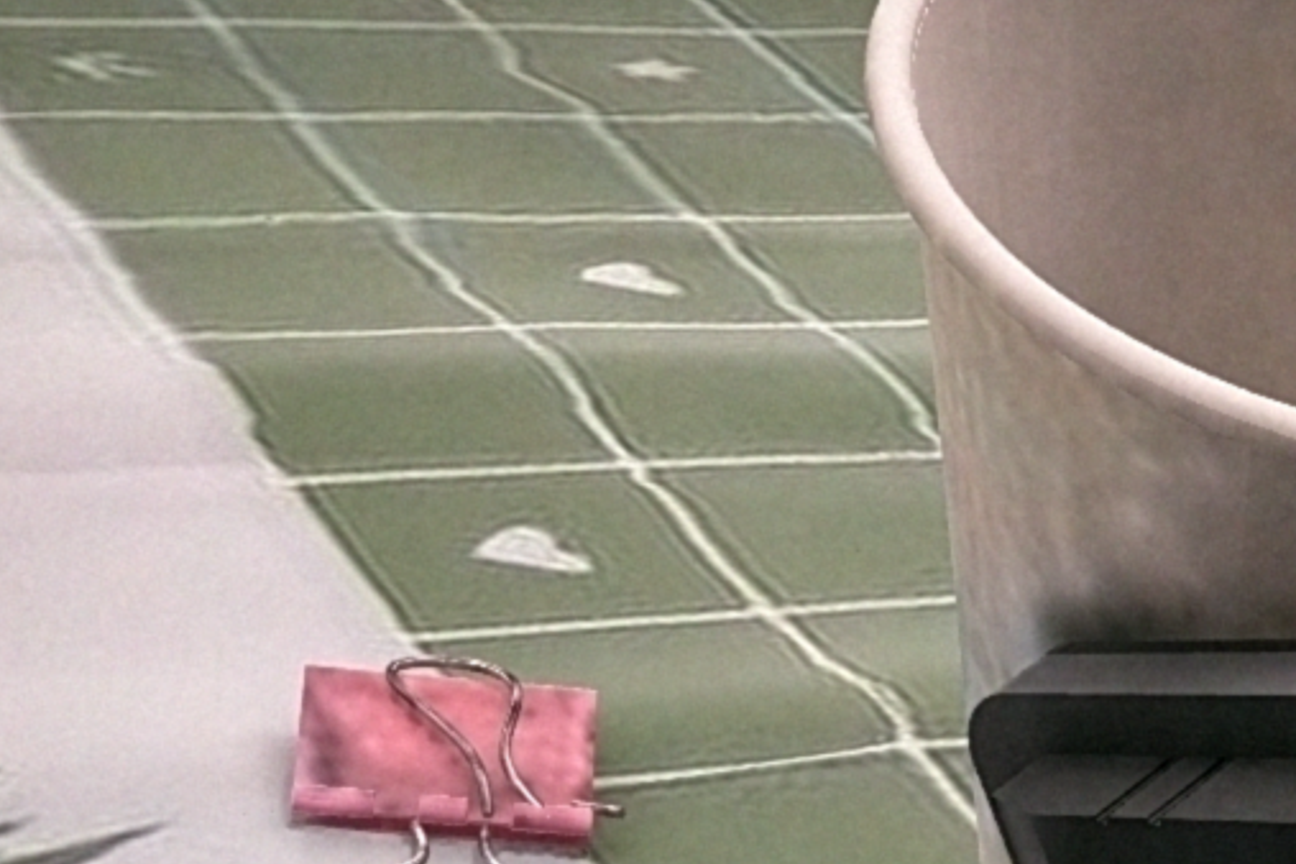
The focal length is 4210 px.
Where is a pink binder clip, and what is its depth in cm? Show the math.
Pixel: (497, 745)
Opposite edges: (293, 787), (593, 787)
Span in pixels = 593 - 293 = 300 px
Physical span ~ 3.4 cm
Distance from the camera = focal length * physical span / span in pixels = 4210 * 3.4 / 300 = 47.7 cm
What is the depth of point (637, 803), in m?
0.492
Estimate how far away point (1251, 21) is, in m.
0.284
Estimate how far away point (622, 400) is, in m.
0.601
